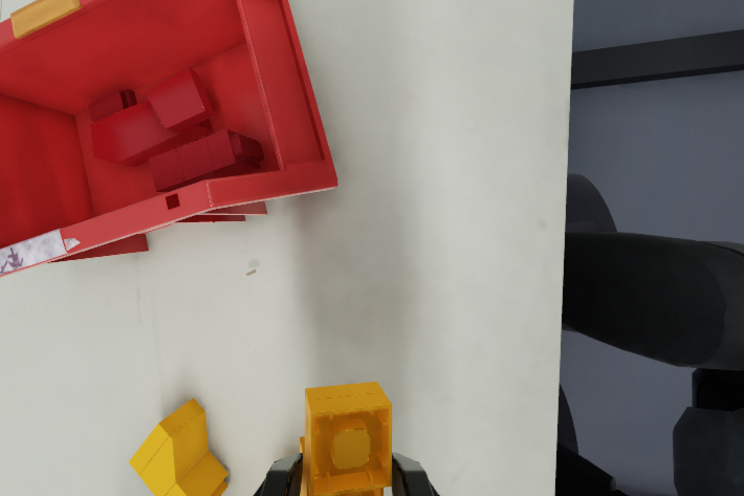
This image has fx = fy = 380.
Question: Checking: how far is the red block at (157, 132) from my camera right now? Reply in plain English.
Answer: From the lens, the red block at (157, 132) is about 22.6 centimeters away.

Question: Should the hand be moved left or right to match up with the slanted orange block at (162, 454)? Reply in plain English.
Answer: From the hand's current position, the slanted orange block at (162, 454) is to the left.

Question: Before grasping the red block at (157, 132), should you move the gripper right?
Answer: no

Question: Please estimate how far the slanted orange block at (162, 454) lies ahead of the gripper tips along its pointing axis. Reply in plain English.
Answer: Ignoring sideways offset, the slanted orange block at (162, 454) is ahead of the fingertips along the gripper's axis by 5.4 centimeters.

Question: In the gripper's frame of reference, is the red block at (157, 132) up or down from the jaws' axis, and how much? Reply in plain English.
Answer: In the wrist view, the vertical jog that puts the tool tip in line with the red block at (157, 132) is 14.5 centimeters up.

